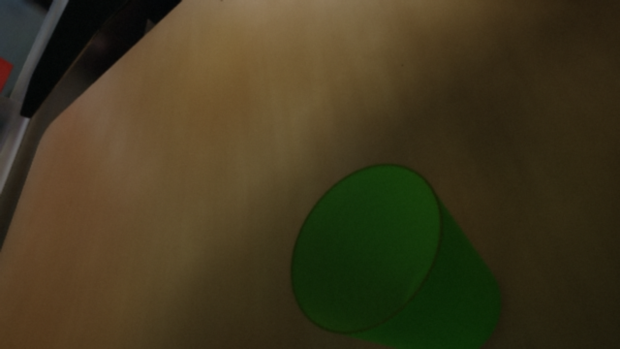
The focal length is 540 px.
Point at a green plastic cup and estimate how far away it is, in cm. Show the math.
Pixel: (348, 274)
Endpoints: (298, 232), (496, 280)
Size in pixels = √((496 − 298)² + (280 − 232)²) = 204 px
True size ≈ 9.5 cm
Distance from the camera = focal length × true size / size in pixels = 540 × 9.5 / 204 = 25.1 cm
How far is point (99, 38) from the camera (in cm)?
116.7
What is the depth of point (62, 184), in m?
0.756
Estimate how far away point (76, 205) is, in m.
0.684
